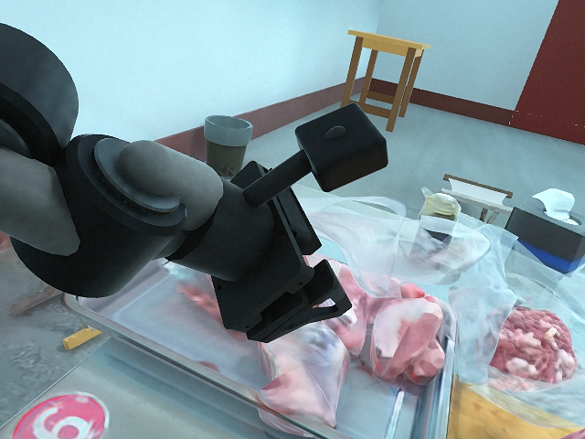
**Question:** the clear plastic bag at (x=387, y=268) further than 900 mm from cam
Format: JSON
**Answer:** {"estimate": false}

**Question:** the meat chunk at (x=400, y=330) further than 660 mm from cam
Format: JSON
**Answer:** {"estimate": false}

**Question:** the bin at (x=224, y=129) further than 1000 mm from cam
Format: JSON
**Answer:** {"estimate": true}

